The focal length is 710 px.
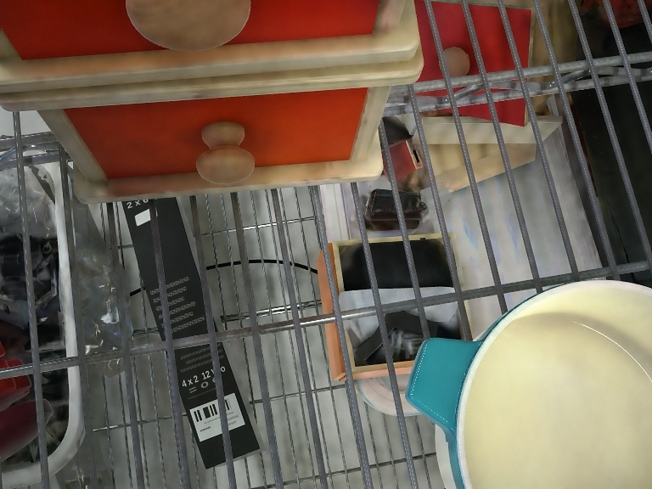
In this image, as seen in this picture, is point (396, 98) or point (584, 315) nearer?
point (584, 315)

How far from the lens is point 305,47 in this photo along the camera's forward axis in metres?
0.239

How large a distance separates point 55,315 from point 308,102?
22.99 inches

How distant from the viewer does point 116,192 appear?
1.101 ft

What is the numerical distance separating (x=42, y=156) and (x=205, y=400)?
18.02 inches

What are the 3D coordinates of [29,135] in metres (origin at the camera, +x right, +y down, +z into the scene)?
(-0.148, -0.055, 0.354)

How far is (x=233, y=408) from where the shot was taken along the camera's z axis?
77.5 centimetres

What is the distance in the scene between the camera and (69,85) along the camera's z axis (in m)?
0.237

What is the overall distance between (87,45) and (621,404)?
0.908 feet

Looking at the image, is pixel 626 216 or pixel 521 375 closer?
pixel 521 375

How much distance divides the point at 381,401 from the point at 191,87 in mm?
540

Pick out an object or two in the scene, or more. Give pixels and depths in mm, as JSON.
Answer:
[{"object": "wooden drawer box", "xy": [278, 149], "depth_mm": 325}]

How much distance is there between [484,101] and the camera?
403mm

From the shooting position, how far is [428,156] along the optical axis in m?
0.362

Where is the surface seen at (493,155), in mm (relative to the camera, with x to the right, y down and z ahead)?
(173, -91, 729)

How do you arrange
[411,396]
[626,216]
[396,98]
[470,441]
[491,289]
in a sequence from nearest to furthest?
1. [411,396]
2. [470,441]
3. [491,289]
4. [396,98]
5. [626,216]

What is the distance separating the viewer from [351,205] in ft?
2.623

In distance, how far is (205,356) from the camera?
78.8 cm
